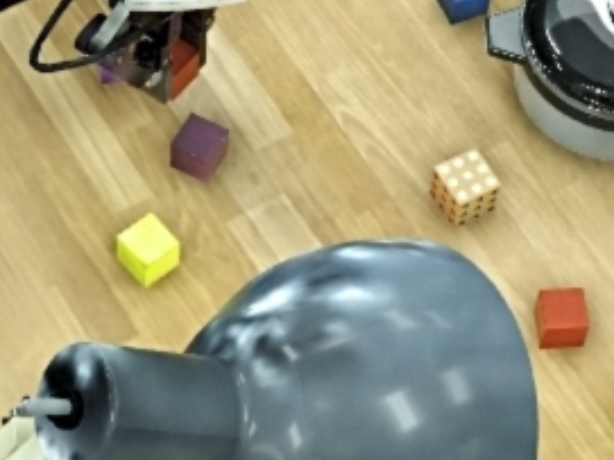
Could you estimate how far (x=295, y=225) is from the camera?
152.9 centimetres

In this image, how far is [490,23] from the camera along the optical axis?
5.059 feet

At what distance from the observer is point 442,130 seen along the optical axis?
1568 millimetres

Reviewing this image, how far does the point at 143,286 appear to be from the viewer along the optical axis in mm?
1502

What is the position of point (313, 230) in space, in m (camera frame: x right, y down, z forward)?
(0.004, 0.000, 1.528)

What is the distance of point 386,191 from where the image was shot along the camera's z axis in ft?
5.066

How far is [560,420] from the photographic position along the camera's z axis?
4.846 ft

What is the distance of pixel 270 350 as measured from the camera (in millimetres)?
946

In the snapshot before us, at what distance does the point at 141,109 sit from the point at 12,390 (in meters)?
0.201

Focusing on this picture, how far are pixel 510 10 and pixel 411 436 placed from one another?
0.651 meters

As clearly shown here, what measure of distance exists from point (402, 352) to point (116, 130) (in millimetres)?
636

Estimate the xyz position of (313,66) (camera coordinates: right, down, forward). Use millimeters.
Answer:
(4, -99, 1585)

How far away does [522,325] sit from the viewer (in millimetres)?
1505

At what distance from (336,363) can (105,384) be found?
0.293 ft
